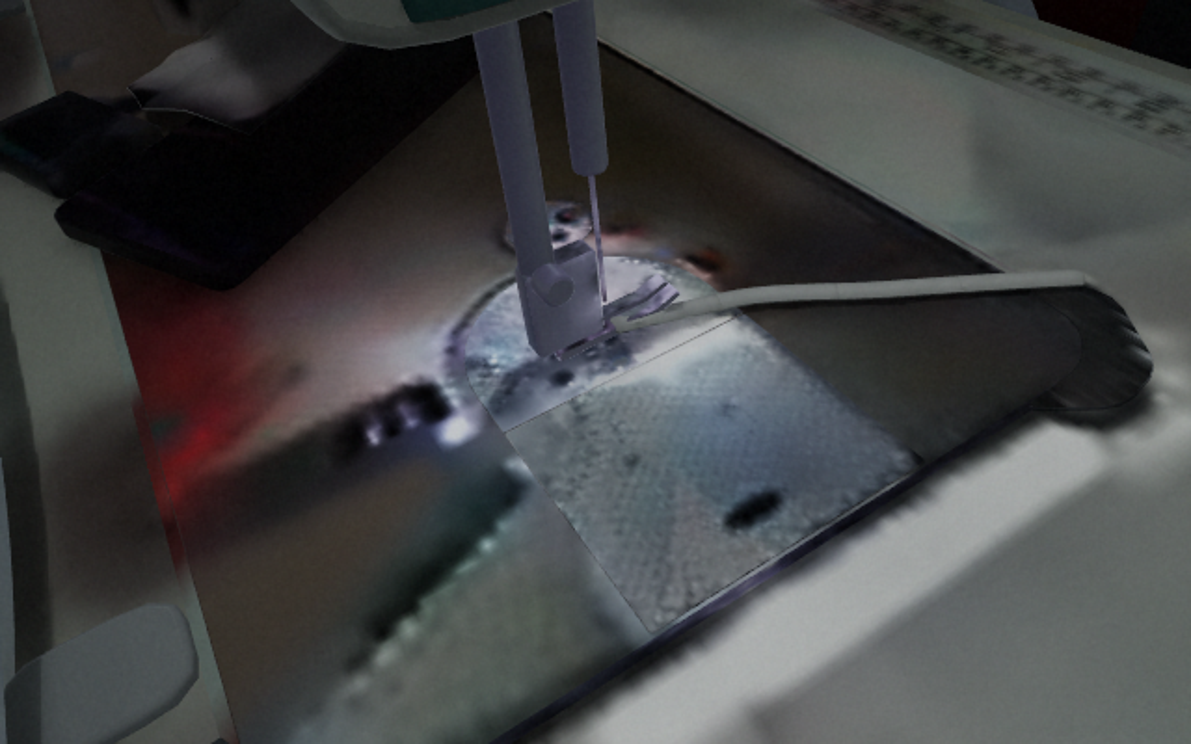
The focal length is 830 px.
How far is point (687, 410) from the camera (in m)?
0.167
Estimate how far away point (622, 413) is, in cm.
16.8
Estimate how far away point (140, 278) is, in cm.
21.9
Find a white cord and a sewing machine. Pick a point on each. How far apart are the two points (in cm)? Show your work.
White cord: at (1030, 283), depth ≈ 18.0 cm
Sewing machine: at (454, 438), depth ≈ 16.7 cm
Offset across the image ≈ 12.8 cm
Depth offset = 18.0 - 16.7 = 1.3 cm
Straight-line distance = sqrt(offset across the image^2 + depth offset^2) = sqrt(12.8^2 + 1.3^2) = 12.9 cm
